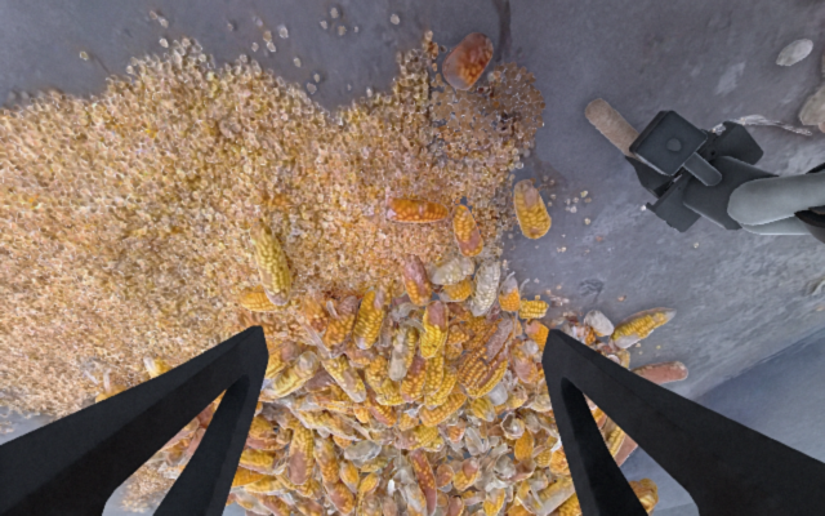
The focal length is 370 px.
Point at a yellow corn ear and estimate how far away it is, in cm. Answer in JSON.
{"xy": [534, 225], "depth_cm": 46.1}
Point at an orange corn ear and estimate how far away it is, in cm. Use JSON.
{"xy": [409, 207], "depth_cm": 44.5}
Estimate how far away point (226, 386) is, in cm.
9.2
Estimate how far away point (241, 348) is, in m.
0.099
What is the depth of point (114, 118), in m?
0.395
